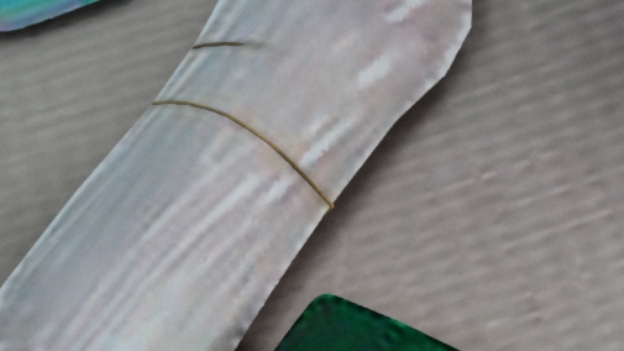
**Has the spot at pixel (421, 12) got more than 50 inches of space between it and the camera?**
nope

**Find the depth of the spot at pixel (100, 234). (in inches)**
About 39.2 inches from the camera.

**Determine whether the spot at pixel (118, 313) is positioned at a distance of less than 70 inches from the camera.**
yep

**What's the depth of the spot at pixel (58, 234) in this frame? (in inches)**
Somewhere near 39.9 inches.

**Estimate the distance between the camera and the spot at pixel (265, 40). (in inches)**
About 40.4 inches from the camera.

